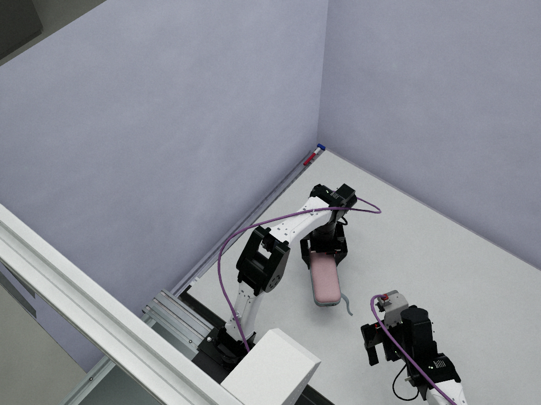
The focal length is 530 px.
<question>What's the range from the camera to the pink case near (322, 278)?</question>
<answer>Roughly 1.43 meters from the viewpoint.</answer>
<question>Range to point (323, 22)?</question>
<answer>Somewhere near 1.50 meters.</answer>
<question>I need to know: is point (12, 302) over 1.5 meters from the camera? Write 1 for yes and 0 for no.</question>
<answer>1</answer>
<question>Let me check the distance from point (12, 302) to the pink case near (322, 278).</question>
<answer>roughly 1.62 meters</answer>
